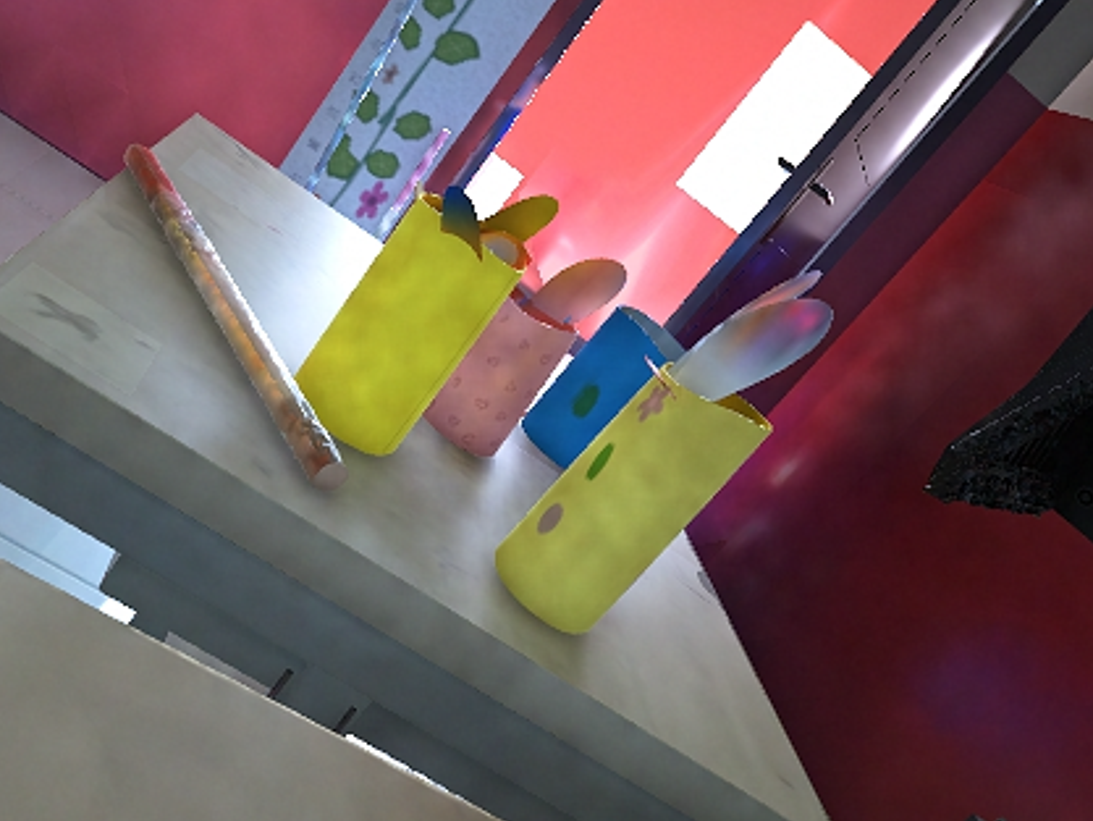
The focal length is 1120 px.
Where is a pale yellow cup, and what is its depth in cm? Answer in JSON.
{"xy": [562, 575], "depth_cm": 54.8}
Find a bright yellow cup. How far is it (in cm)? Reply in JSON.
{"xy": [402, 321], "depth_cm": 55.4}
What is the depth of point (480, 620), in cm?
51.5
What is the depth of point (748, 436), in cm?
51.9
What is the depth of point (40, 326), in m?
0.47
